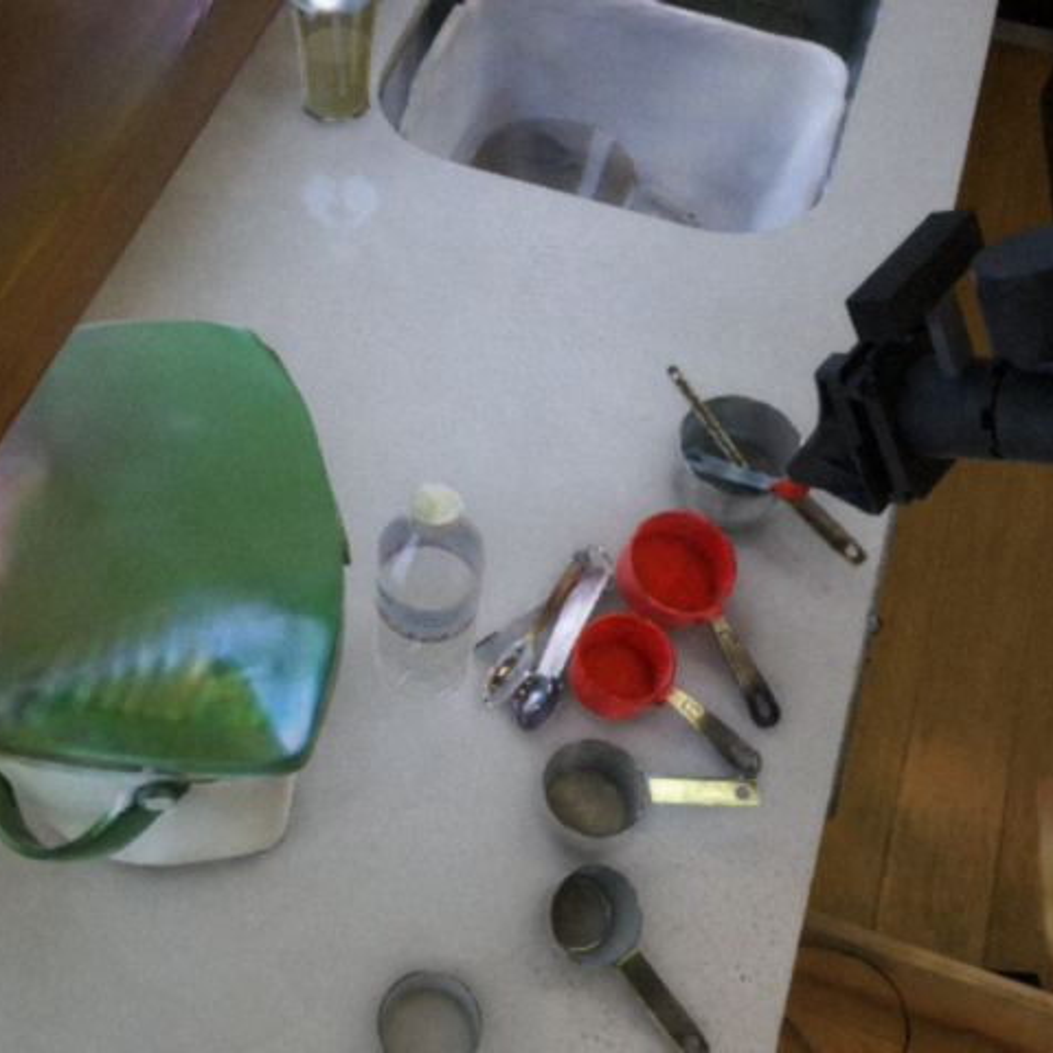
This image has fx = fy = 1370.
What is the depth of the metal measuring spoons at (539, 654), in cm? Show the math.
True span ≈ 12.1 cm
Edges: (489, 705), (616, 578)
Apparent span = sqrt((616 - 489)^2 + (705 - 578)^2) = 180 px
Distance = focal length * true span / apparent span = 1370 * 12.1 / 180 = 92.1 cm
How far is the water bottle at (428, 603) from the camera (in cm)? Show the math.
True span ≈ 6.2 cm
Edges: (373, 603), (479, 603)
Apparent span = 479 - 373 = 106 px
Distance = focal length * true span / apparent span = 1370 * 6.2 / 106 = 80.1 cm
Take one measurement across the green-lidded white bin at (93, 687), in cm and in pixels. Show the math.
True span ≈ 28.7 cm
Edges: (97, 861), (141, 318)
Apparent span = sqrt((141 - 97)^2 + (861 - 318)^2) = 545 px
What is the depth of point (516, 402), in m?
1.008
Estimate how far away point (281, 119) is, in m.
1.171
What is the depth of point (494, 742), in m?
0.859
